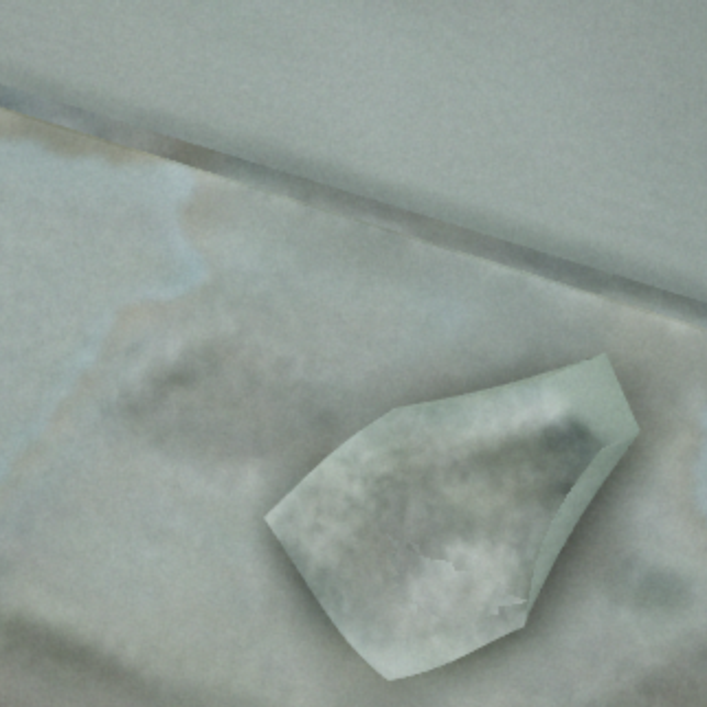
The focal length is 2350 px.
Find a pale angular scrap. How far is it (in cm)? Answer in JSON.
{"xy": [396, 560], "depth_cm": 29.9}
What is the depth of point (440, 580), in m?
0.30
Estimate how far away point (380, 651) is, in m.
0.30
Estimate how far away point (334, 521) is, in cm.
30.5
